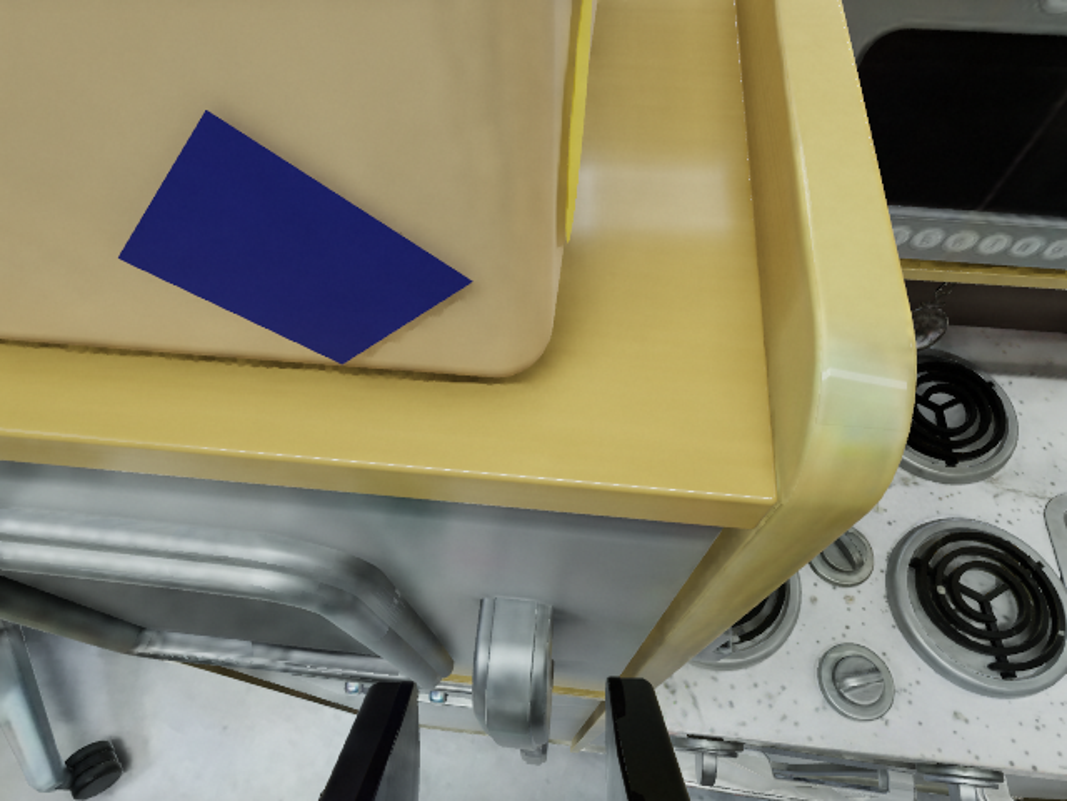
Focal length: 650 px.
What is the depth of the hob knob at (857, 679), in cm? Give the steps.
Physical span: about 3.4 cm
Edge pixels: (857, 656), (857, 705)
Span in pixels = 705 - 656 = 49 px
Depth = focal length * physical span / span in pixels = 650 * 3.4 / 49 = 45.1 cm
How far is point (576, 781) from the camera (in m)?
0.942
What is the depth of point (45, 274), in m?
0.081
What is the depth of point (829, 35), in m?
0.109
